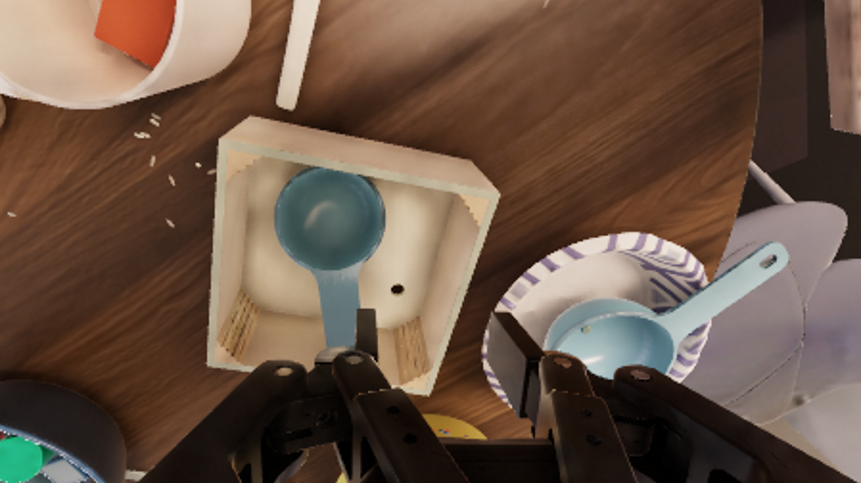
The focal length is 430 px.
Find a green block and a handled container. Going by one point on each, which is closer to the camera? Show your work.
Green block: at (27, 455), depth ≈ 26.3 cm
Handled container: at (641, 344), depth ≈ 30.6 cm
Compare the depths: 26.3 < 30.6
Closer: green block
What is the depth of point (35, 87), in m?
0.147
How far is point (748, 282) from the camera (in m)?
0.259
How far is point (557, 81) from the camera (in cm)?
24.5
